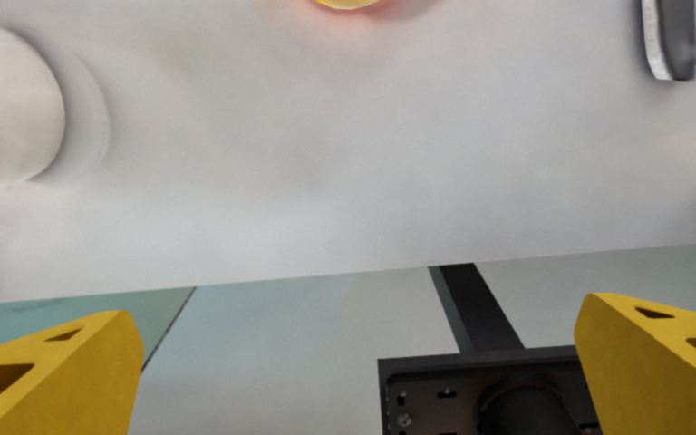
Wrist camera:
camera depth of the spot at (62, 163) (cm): 29.2
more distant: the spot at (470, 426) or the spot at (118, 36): spot at (470, 426)
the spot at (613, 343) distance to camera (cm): 8.5
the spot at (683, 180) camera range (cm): 30.0
